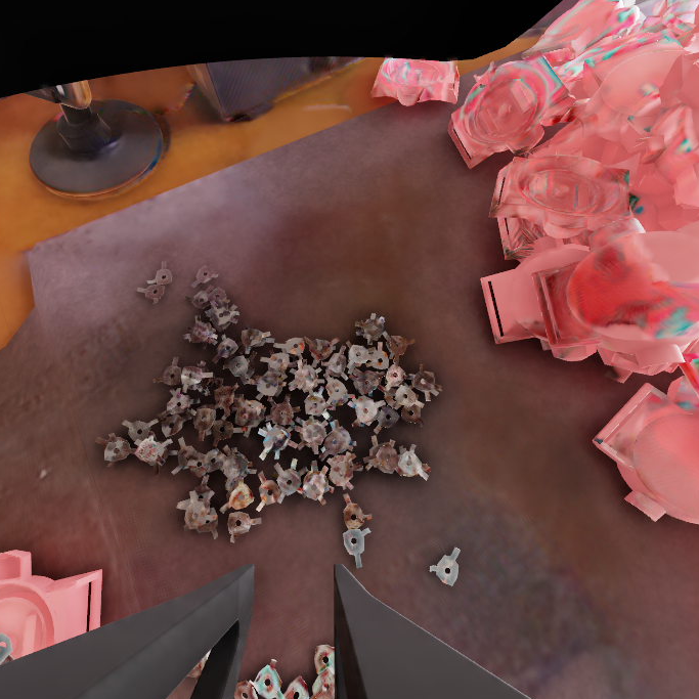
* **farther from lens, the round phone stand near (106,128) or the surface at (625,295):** The round phone stand near (106,128)
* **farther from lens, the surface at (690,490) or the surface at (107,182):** The surface at (107,182)
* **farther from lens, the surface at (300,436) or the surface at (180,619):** The surface at (300,436)
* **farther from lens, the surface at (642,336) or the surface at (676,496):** The surface at (676,496)
